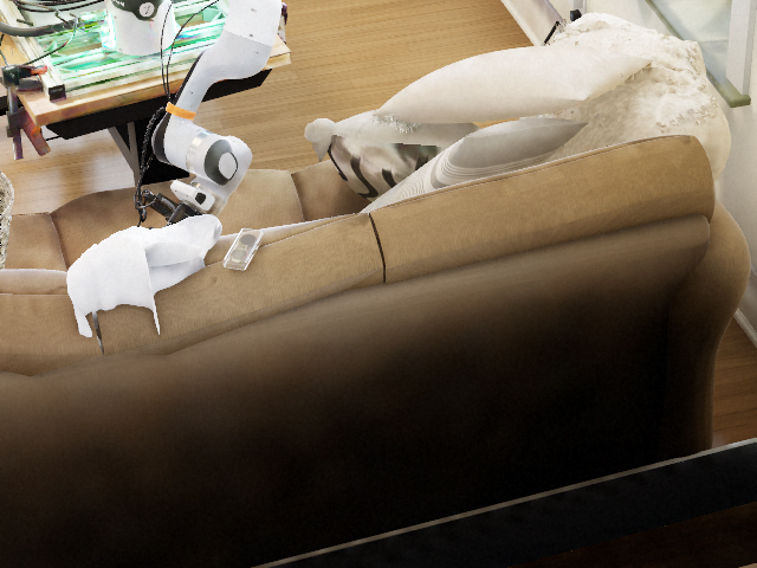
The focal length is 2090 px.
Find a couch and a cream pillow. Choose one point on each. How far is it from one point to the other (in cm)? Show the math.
Couch: at (558, 199), depth ≈ 401.7 cm
Cream pillow: at (549, 76), depth ≈ 416.3 cm
Difference across the image ≈ 25.1 cm
Depth difference = 416.3 − 401.7 = 14.6 cm
Distance = √(difference across the image² + depth difference²) = √(25.1² + 14.6²) = 29.0 cm
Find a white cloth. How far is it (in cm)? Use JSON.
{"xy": [110, 278], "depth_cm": 379.6}
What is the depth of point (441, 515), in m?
4.36
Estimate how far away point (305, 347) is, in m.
4.00
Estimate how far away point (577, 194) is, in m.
4.02
